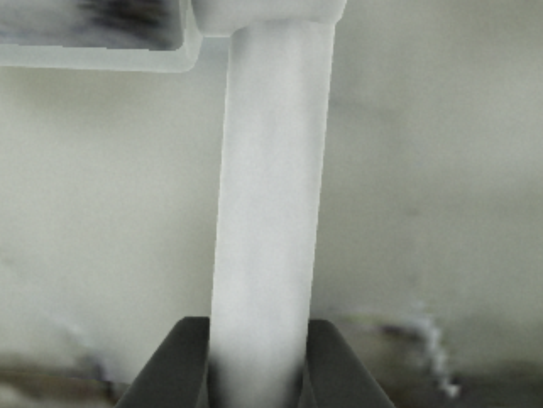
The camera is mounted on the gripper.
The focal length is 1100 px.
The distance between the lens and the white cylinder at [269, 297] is 10 cm.
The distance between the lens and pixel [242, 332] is 10 cm.
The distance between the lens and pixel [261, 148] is 9 cm.
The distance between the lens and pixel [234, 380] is 10 cm.
